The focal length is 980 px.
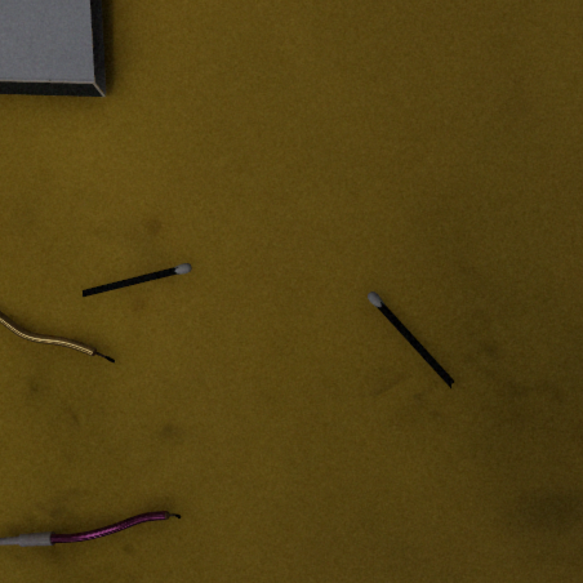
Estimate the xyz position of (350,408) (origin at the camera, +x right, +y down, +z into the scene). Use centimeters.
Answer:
(2.1, 4.2, 35.8)

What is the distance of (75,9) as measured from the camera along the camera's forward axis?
31.6 centimetres

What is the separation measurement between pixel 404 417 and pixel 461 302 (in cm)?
4.8

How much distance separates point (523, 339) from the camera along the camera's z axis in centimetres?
33.8

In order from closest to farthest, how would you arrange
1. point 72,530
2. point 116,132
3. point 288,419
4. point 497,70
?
point 497,70, point 116,132, point 288,419, point 72,530

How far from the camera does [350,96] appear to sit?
321 millimetres

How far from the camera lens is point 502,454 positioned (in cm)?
35.3

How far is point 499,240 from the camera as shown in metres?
0.33

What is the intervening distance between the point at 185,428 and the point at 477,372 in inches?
4.38

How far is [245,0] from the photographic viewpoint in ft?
1.04

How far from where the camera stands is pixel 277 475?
14.65 inches

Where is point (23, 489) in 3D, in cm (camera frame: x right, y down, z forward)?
(-10.8, 8.0, 39.5)

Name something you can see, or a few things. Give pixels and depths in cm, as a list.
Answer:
- purple candle [159,515]: 38.2 cm

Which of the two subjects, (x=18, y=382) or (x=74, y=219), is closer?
(x=74, y=219)

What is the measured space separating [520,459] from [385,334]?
6.6 cm

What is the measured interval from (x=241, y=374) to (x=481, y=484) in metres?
0.10

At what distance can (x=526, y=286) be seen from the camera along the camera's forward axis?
0.33 metres

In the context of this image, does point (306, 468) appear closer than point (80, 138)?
No
